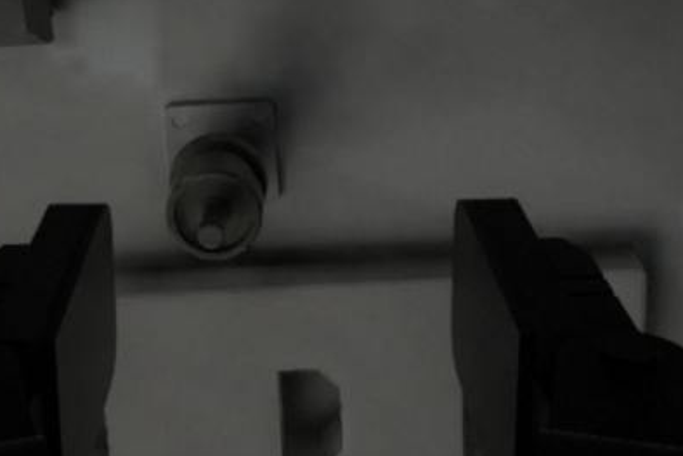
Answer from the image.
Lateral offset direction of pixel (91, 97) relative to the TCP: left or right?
left
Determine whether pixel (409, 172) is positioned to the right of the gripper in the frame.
yes
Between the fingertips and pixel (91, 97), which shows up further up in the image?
pixel (91, 97)
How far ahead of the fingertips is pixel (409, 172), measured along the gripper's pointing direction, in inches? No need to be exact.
2 in
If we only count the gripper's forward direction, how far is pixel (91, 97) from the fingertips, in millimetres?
56 mm
